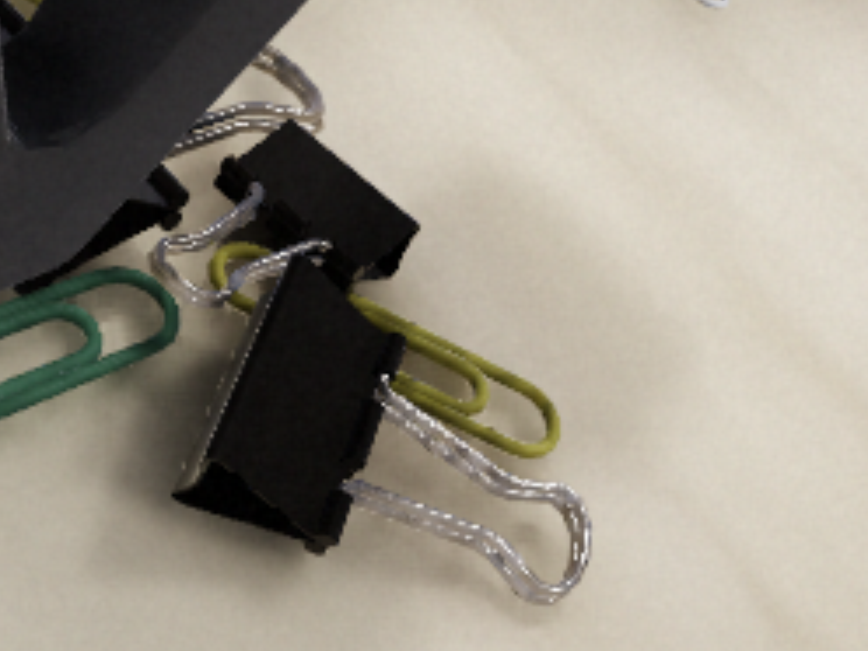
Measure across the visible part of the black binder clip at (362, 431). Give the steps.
Physical size ≈ 3.2 cm
Endpoints: (224, 371), (590, 531)
Size in the image = √((590 - 224)² + (531 - 371)²) = 399 px
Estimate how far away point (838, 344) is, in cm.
13.1
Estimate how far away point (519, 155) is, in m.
0.12
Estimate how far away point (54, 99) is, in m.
0.05
